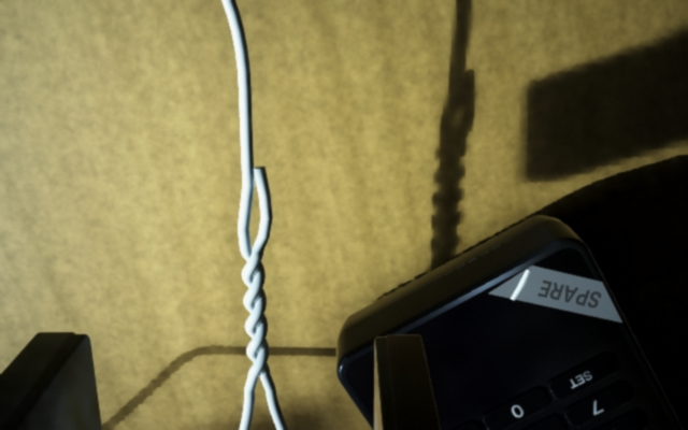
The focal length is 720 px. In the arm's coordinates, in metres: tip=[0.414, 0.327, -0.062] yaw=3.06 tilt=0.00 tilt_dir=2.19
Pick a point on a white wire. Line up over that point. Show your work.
White wire: pixel (256, 348)
Where the gripper would land: (257, 304)
Error right in the picture ≈ 0.000 m
Error up in the picture ≈ -0.008 m
Picture right, in the arm's axes = (cos(yaw), sin(yaw)) = (cos(3.06), sin(3.06)) = (-0.997, 0.082)
Picture up, in the arm's axes = (-sin(yaw), cos(yaw)) = (-0.082, -0.997)
Move = error right · picture right + error up · picture up = 0.000 · (-0.997, 0.082) + (-0.008) · (-0.082, -0.997) = (0.001, 0.008) m
Target = tip + move = (0.414, 0.327) + (0.001, 0.008) = (0.415, 0.335) m
Length of the move = √(0.001² + 0.008²) = 0.008 m
Lined up before the move (within 0.02 m)? 0.008 < 0.02, so yes
